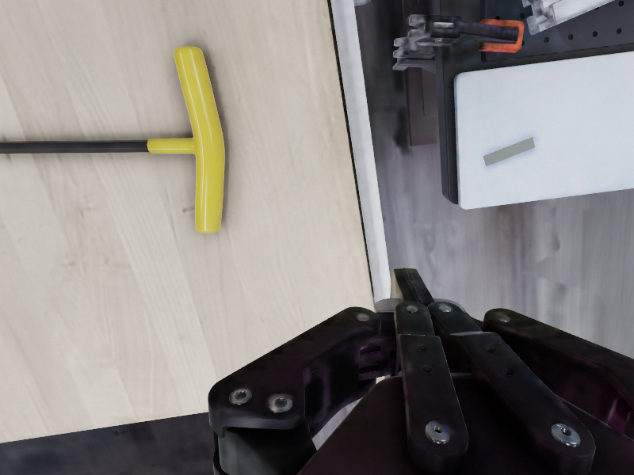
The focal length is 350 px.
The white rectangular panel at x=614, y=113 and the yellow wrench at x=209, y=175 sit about 0.427m from each other.
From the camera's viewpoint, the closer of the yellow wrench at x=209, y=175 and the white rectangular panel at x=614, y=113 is the yellow wrench.
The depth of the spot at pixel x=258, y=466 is 0.078m.
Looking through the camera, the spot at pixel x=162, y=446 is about 1.495m away.
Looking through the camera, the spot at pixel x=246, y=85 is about 0.258m away.
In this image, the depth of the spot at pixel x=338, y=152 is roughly 0.268m.
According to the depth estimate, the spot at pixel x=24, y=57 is 0.264m from the camera.
